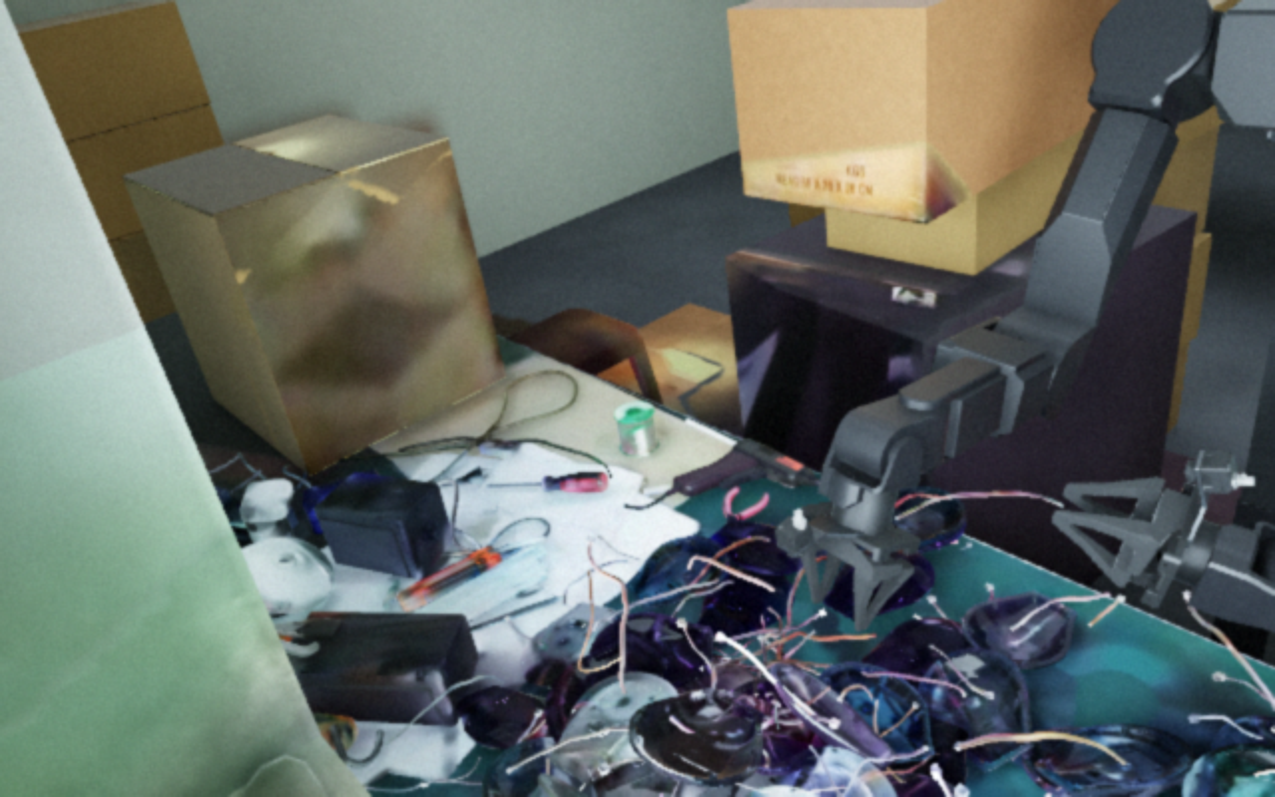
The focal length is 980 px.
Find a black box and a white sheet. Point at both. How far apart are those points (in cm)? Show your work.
Black box: pixel (371, 517), depth ≈ 114.4 cm
White sheet: pixel (626, 483), depth ≈ 127.3 cm
Offset across the image ≈ 29.9 cm
Depth offset = 127.3 - 114.4 = 12.9 cm
Total distance = sqrt(offset across the image^2 + depth offset^2) = sqrt(29.9^2 + 12.9^2) = 32.6 cm
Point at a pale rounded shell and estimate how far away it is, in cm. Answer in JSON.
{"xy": [598, 704], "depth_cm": 82.8}
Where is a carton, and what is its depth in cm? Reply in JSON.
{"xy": [329, 214], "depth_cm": 132.4}
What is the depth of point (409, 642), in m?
0.973
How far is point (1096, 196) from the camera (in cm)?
106.0
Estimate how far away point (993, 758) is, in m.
0.829
